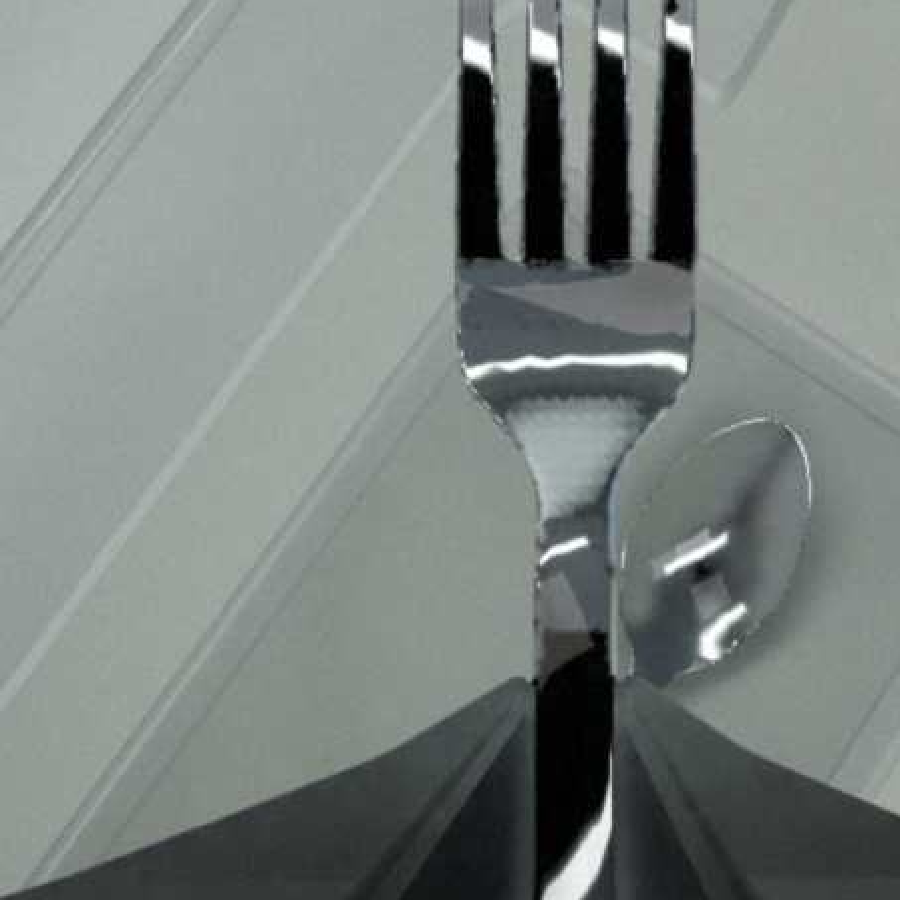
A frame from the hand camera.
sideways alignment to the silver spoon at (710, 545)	1.2 in to the right
